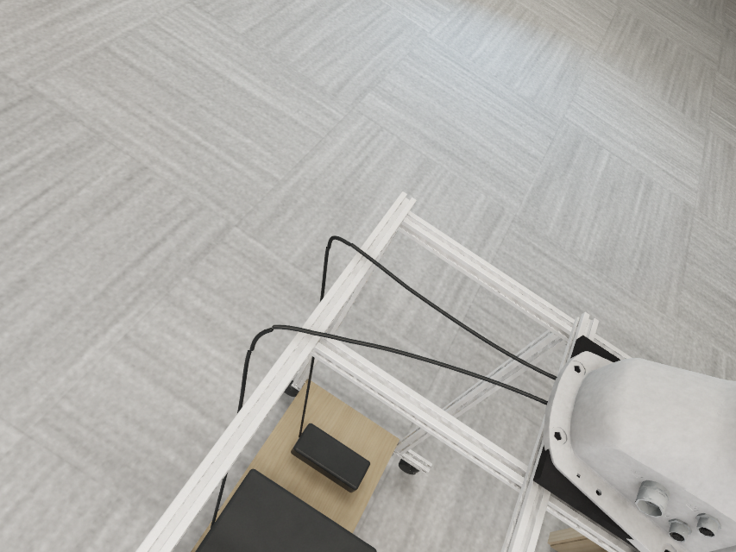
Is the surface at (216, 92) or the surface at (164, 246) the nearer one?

surface at (164, 246)

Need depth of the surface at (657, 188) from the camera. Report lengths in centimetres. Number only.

201

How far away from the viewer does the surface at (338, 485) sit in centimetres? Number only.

101

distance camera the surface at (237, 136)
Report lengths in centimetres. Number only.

149

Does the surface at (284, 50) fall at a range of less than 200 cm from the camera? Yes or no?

Yes

